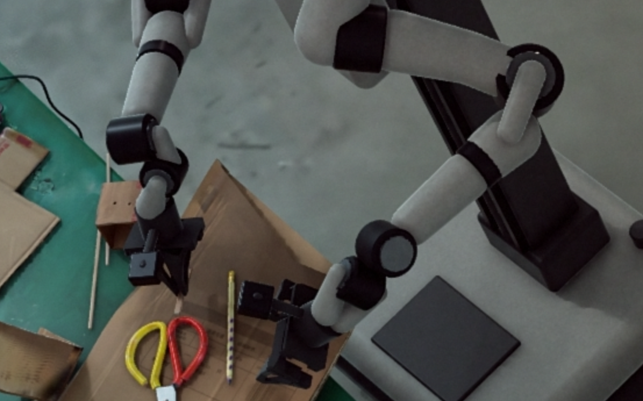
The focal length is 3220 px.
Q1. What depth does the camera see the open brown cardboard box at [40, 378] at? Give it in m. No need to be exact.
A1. Its depth is about 4.4 m.

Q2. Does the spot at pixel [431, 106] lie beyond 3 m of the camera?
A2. Yep.

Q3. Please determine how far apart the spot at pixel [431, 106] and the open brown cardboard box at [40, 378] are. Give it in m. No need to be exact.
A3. About 0.7 m apart.

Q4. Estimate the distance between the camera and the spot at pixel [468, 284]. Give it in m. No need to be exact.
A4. The spot at pixel [468, 284] sits about 5.0 m away.

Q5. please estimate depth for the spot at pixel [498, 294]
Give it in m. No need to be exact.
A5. 5.0 m or so.

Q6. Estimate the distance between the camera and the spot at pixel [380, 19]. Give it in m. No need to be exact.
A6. 4.1 m, roughly.

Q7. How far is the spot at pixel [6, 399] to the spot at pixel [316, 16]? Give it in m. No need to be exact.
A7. Just about 0.8 m.

